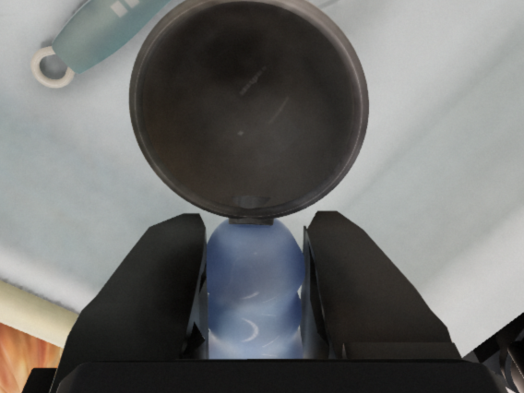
distance gripper fingertips→the spatula? In centimetres, please.
Answer: 8.7 centimetres
